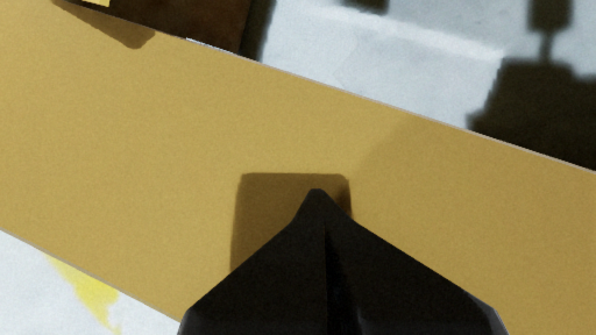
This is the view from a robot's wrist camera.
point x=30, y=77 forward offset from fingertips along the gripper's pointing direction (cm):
7.3
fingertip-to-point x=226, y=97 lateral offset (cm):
left by 4.0
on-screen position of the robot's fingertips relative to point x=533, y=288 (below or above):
above
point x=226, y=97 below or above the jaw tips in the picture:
above
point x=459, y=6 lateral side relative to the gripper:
right
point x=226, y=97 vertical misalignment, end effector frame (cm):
up by 1.0
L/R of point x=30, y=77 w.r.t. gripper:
left
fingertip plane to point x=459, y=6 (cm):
39.7
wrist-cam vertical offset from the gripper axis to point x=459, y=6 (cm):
up by 0.4
